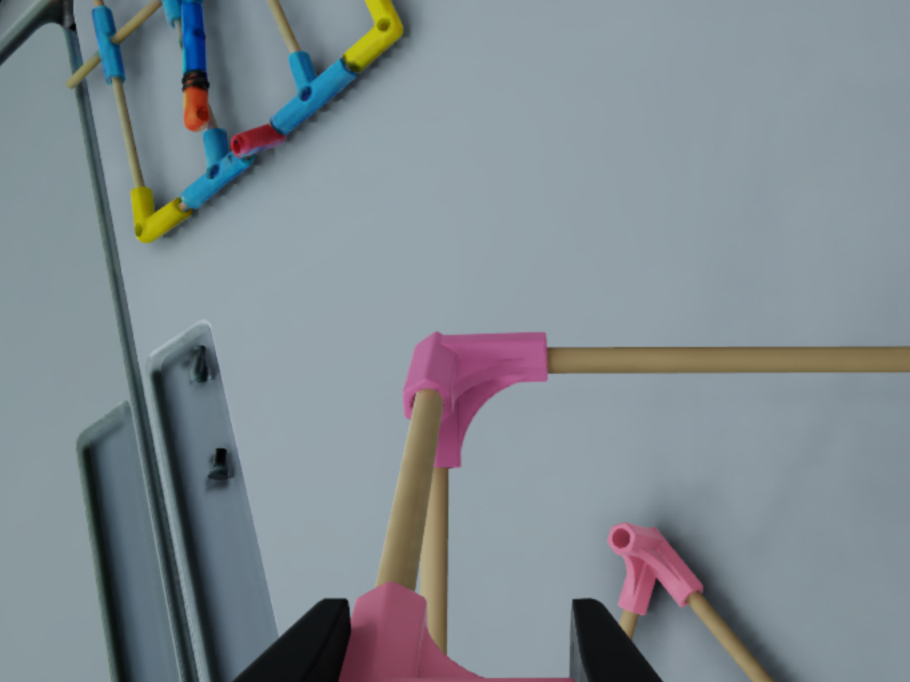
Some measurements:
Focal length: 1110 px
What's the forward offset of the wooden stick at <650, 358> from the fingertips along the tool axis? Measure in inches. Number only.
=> 3.3
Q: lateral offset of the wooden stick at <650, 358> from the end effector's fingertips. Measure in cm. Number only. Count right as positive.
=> 3.0
